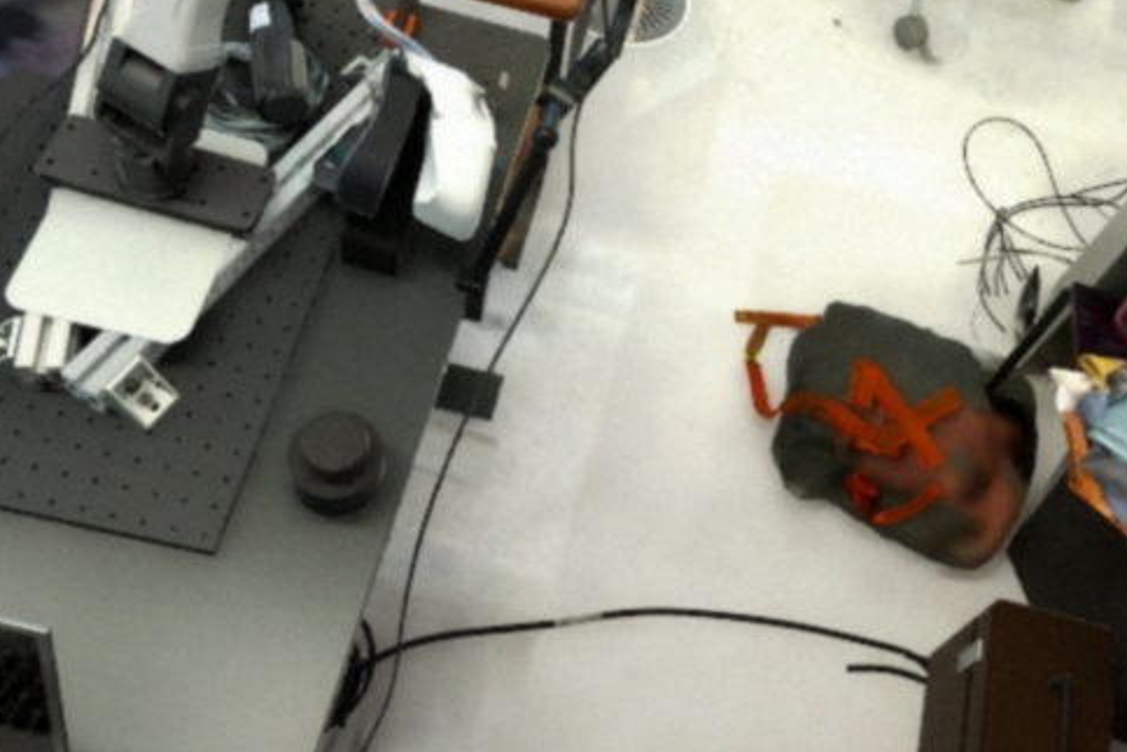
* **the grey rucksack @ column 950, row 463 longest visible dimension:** 0.47 meters
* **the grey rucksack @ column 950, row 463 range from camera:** 2.09 meters
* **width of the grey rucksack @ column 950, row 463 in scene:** 0.33 meters
